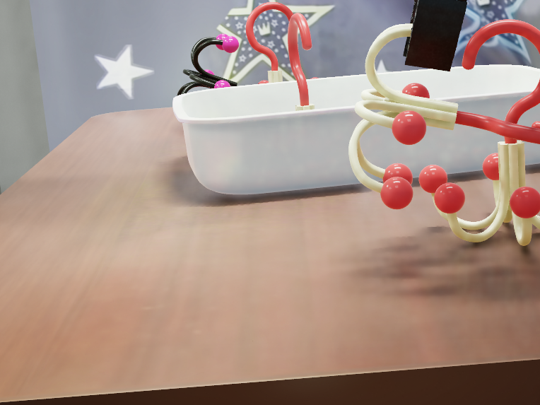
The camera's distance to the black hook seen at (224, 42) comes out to 121 centimetres.
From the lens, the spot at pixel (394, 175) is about 68 centimetres away.
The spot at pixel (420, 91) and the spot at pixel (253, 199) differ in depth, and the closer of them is the spot at pixel (420, 91).
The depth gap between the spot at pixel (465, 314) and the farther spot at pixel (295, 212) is 25 centimetres.
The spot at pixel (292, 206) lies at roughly 83 centimetres from the camera.
